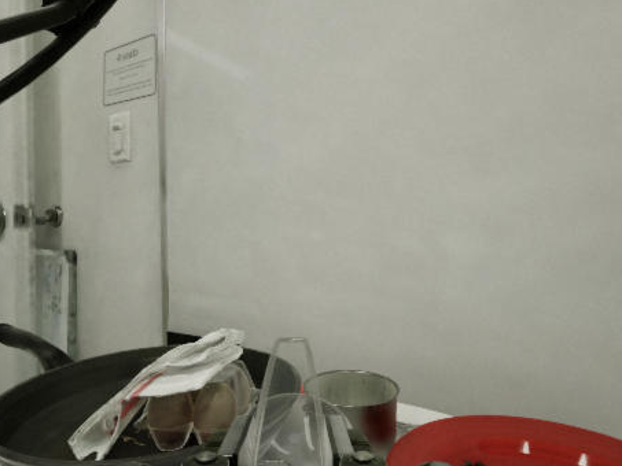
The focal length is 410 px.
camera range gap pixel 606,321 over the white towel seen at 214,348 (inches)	4.3
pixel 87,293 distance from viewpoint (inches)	41.5
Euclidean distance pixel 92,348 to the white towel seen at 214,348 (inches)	31.9
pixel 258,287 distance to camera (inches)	30.6
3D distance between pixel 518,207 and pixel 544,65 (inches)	7.4
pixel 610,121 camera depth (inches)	20.2
